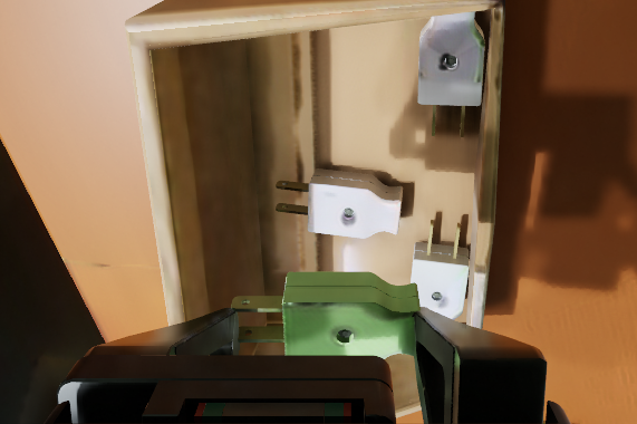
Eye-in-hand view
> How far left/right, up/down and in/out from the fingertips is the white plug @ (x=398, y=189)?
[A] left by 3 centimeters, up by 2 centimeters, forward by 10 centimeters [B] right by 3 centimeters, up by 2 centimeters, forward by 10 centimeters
[B] right by 3 centimeters, up by 2 centimeters, forward by 10 centimeters
